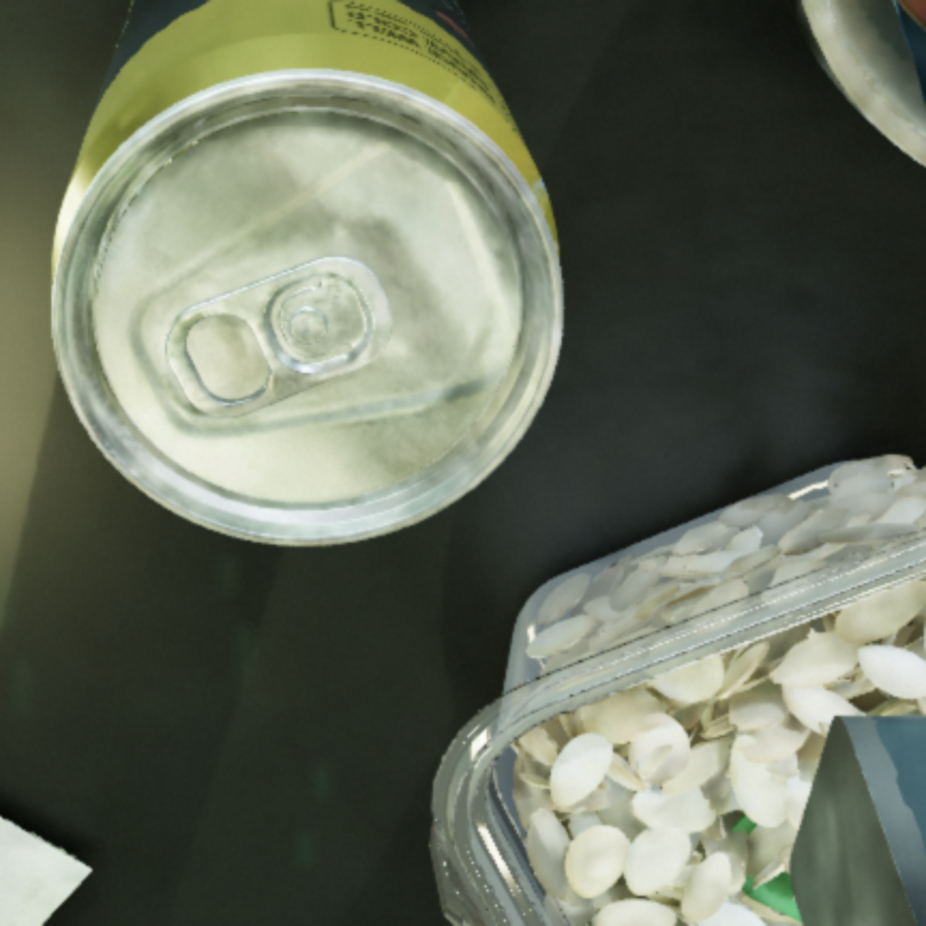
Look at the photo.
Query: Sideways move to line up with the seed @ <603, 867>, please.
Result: right by 63 mm
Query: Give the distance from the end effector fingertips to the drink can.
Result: around 48 mm
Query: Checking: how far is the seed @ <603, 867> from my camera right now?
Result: around 324 mm
